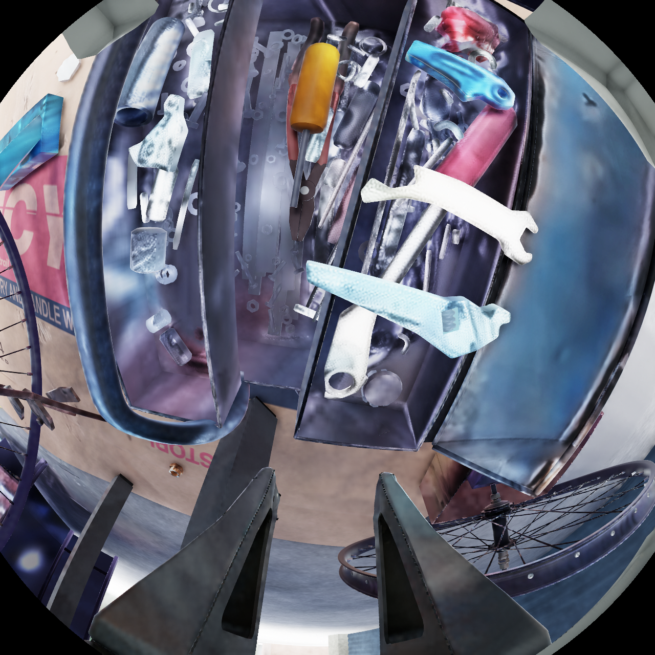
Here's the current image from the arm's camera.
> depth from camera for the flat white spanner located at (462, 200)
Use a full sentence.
The flat white spanner located at (462, 200) lies at roughly 12.2 cm from the camera.
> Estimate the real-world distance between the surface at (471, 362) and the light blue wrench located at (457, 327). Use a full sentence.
As the crow flies, the surface at (471, 362) to the light blue wrench located at (457, 327) is 4.8 cm.
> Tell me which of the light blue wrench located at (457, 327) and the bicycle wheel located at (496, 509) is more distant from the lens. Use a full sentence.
Between the bicycle wheel located at (496, 509) and the light blue wrench located at (457, 327), the one that lies farther from the camera is the bicycle wheel.
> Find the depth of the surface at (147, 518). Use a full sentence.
The camera sees the surface at (147, 518) at a depth of 52.8 cm.
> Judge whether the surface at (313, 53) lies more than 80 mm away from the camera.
yes
